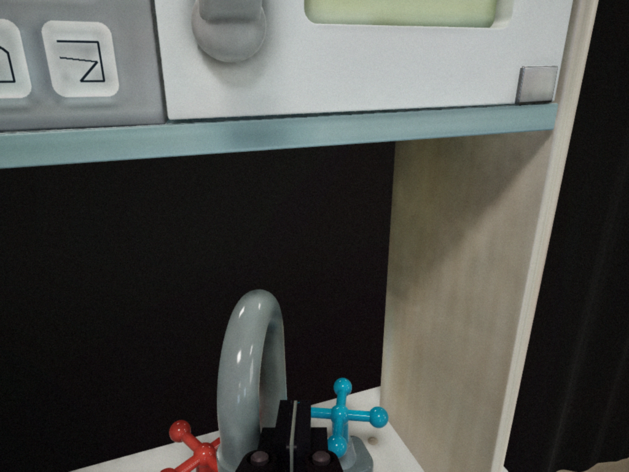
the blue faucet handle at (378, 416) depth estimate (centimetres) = 27.6
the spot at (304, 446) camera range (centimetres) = 16.5
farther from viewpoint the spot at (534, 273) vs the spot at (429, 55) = spot at (534, 273)
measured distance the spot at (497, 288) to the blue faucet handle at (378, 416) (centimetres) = 11.6
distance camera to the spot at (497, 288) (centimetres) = 21.9
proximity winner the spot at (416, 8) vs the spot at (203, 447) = spot at (416, 8)
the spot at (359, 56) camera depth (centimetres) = 13.9
